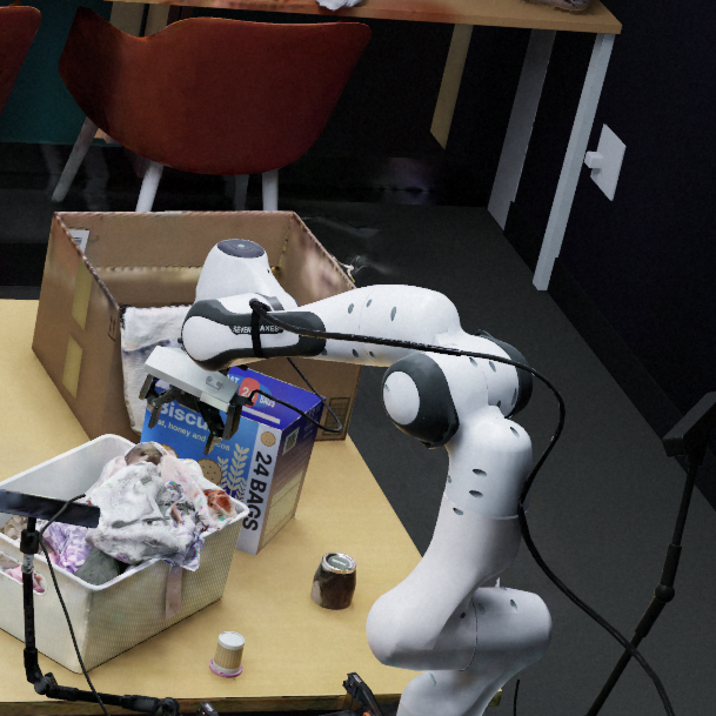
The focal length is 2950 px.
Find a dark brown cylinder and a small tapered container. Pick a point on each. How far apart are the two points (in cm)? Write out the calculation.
Dark brown cylinder: at (330, 587), depth ≈ 463.7 cm
Small tapered container: at (226, 648), depth ≈ 441.3 cm
Gap across the image ≈ 18.1 cm
Depth gap = 463.7 - 441.3 = 22.4 cm
Distance = sqrt(gap across the image^2 + depth gap^2) = sqrt(18.1^2 + 22.4^2) = 28.8 cm
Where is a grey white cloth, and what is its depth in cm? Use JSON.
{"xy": [124, 539], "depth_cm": 435.6}
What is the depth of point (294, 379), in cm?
503.9
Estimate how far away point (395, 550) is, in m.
4.86
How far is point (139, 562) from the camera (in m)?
4.38
